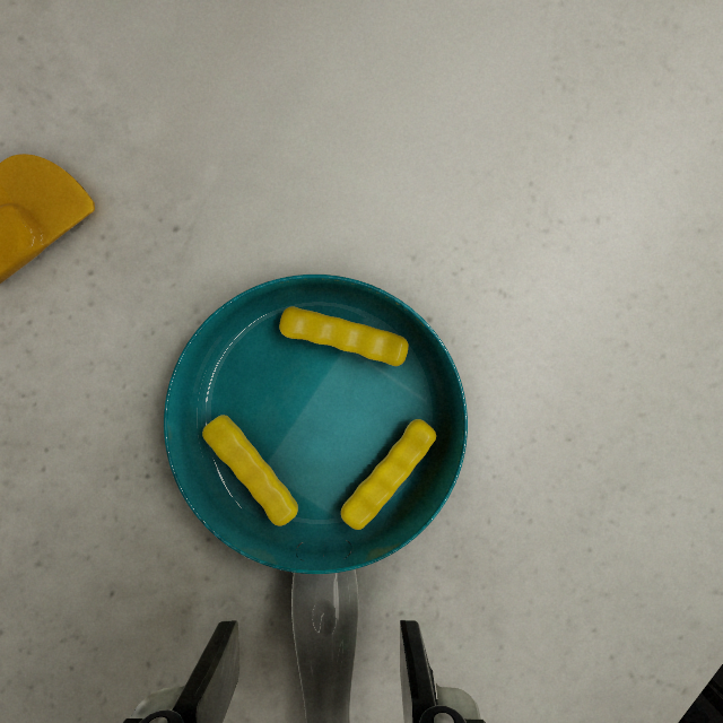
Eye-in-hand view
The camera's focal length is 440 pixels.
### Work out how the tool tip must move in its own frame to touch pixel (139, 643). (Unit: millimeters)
85 mm left, 30 mm down, 37 mm forward.

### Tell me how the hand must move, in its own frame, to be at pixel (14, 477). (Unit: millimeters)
137 mm left, 46 mm up, 37 mm forward.

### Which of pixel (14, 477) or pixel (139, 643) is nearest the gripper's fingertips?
Pixel (139, 643).

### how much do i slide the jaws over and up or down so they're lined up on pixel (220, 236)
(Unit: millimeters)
45 mm left, 149 mm up.

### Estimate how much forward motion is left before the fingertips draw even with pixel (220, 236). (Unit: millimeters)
38 mm.

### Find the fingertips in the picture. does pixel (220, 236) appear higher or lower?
Higher.

